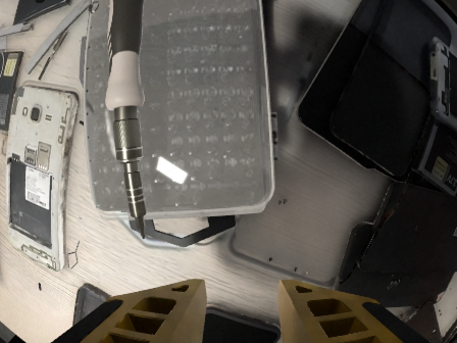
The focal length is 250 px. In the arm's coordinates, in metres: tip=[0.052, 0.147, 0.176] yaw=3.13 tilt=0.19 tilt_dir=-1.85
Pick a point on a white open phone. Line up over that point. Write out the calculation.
White open phone: at (44, 157)
Spot straight below the gripper: (236, 223)
Error right in the image: about -0.146 m
Error up in the image: about 0.048 m
Image right, in the arm's axes = (cos(yaw), sin(yaw)) = (cos(3.13), sin(3.13)) = (-1.000, 0.012)
Image up, in the arm's axes = (-sin(yaw), cos(yaw)) = (-0.012, -1.000)
Move = error right * image right + error up * image up = -0.146 * (-1.000, 0.012) + 0.048 * (-0.012, -1.000) = (0.145, -0.050) m
Target = tip + move = (0.052, 0.147) + (0.145, -0.050) = (0.197, 0.097) m
Distance to move = sqrt(0.145^2 + (-0.050)^2) = 0.153 m
Lined up to begin with (within 0.02 m)? 0.153 >= 0.02, so no
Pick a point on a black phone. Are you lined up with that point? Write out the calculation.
Black phone: at (400, 57)
Spot straight below the gripper: (236, 223)
Error right in the image: about 0.117 m
Error up in the image: about 0.121 m
Image right, in the arm's axes = (cos(yaw), sin(yaw)) = (cos(3.13), sin(3.13)) = (-1.000, 0.012)
Image up, in the arm's axes = (-sin(yaw), cos(yaw)) = (-0.012, -1.000)
Move = error right * image right + error up * image up = 0.117 * (-1.000, 0.012) + 0.121 * (-0.012, -1.000) = (-0.118, -0.120) m
Target = tip + move = (0.052, 0.147) + (-0.118, -0.120) = (-0.066, 0.027) m
Distance to move = sqrt((-0.118)^2 + (-0.120)^2) = 0.168 m
Lined up (within 0.02 m)? 0.168 >= 0.02, so no
